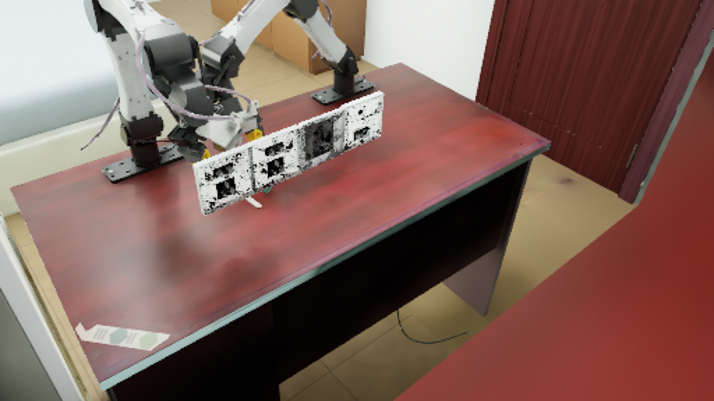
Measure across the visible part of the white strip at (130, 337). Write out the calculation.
Physical size ~ 14.9 cm
Opposite edges: (77, 330), (160, 342)
Size in the image = sqrt((160 - 77)**2 + (342 - 330)**2) = 84 px
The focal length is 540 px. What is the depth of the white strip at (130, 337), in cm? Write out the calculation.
Depth = focal length * physical size / size in the image = 540 * 14.9 / 84 = 95.8 cm
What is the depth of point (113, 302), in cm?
99.1
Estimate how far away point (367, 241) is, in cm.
115.3
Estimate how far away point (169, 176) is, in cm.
129.5
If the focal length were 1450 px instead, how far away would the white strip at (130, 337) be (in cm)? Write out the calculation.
Depth = focal length * physical size / size in the image = 1450 * 14.9 / 84 = 257.2 cm
